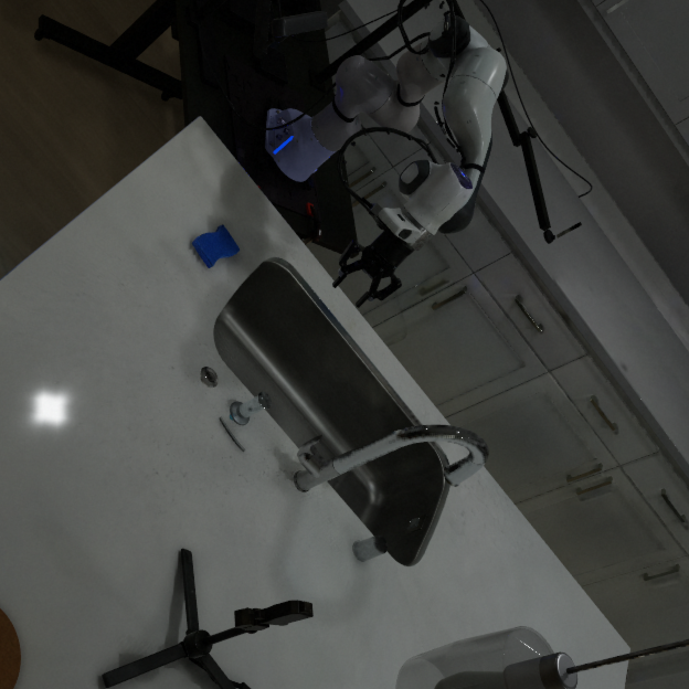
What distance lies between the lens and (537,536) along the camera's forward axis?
280.4 centimetres

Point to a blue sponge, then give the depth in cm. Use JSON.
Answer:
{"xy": [204, 246], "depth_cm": 222.8}

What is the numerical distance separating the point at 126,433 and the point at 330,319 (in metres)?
0.766

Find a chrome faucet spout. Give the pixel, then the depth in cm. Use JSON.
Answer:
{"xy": [403, 438], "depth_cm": 200.6}

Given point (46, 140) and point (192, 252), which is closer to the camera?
point (192, 252)

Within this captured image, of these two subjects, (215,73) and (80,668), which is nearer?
(80,668)

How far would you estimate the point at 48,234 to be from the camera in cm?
318.7

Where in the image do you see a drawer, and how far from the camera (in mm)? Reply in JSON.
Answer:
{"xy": [520, 299], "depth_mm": 3648}

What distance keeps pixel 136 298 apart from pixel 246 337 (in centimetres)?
58.3

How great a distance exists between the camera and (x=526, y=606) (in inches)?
103.56

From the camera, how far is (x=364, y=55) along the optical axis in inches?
131.51

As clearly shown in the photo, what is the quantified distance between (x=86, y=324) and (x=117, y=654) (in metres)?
0.607

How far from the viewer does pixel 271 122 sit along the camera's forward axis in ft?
9.158

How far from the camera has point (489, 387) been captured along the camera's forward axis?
3906mm

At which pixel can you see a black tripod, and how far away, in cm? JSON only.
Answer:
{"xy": [292, 610], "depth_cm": 161.4}

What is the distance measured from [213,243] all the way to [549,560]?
129.7 centimetres

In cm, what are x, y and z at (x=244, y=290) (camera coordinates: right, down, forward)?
(-24.9, -13.4, 254.4)

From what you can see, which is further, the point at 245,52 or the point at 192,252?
the point at 245,52

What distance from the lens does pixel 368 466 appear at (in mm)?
2730

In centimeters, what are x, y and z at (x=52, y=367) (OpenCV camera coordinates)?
(-52.4, 4.1, 183.1)

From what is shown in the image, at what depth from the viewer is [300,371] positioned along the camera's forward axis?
2.636 metres
